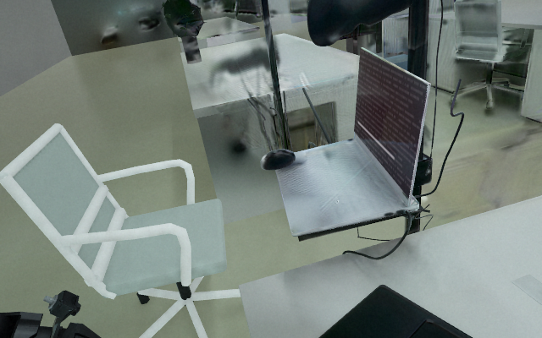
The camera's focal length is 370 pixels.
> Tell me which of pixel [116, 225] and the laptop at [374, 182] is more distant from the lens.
pixel [116, 225]
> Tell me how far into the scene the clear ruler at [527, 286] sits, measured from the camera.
2 feet
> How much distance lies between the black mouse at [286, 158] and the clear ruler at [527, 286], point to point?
2 feet
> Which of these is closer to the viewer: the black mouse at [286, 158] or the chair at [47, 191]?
the black mouse
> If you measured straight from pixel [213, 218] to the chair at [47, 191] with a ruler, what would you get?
2 feet
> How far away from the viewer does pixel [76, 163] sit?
5 feet
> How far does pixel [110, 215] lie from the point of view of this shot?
5 feet
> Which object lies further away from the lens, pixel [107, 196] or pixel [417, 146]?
pixel [107, 196]
